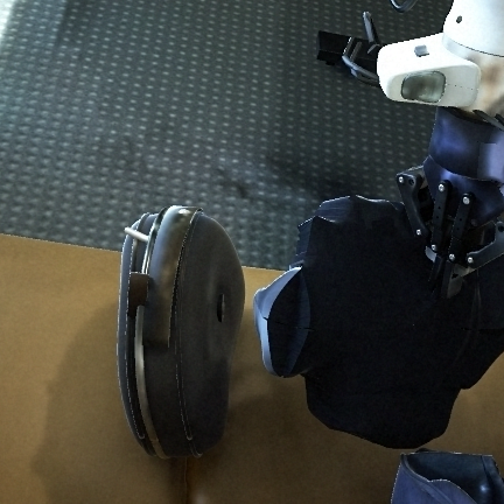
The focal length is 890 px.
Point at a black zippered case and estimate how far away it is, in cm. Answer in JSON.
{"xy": [189, 406], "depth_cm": 77.9}
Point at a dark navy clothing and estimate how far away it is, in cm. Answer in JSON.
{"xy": [358, 250], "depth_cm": 75.6}
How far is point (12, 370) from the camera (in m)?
0.878
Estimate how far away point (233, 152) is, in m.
1.818
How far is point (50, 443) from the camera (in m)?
0.848
